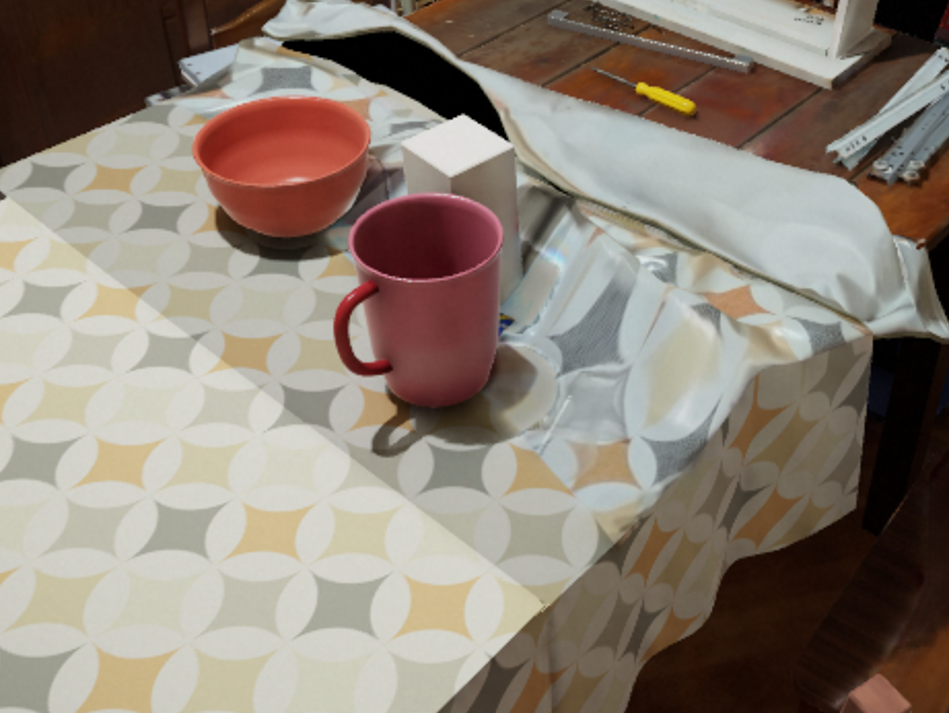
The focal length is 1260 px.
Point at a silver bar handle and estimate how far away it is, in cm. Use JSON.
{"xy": [717, 60], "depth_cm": 159.5}
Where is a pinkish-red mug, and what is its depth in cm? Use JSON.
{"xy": [416, 283], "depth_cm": 97.7}
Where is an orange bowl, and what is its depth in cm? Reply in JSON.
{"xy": [268, 188], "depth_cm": 119.1}
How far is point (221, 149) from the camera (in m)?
1.29
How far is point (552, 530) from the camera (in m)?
0.98
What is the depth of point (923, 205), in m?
1.37
